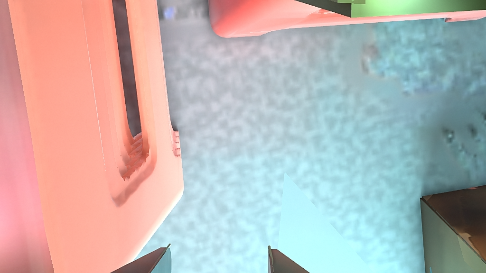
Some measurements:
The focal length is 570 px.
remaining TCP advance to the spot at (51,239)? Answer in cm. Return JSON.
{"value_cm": 11.4}
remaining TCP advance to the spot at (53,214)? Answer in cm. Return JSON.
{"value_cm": 11.7}
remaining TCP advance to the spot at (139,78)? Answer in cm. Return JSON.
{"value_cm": 31.2}
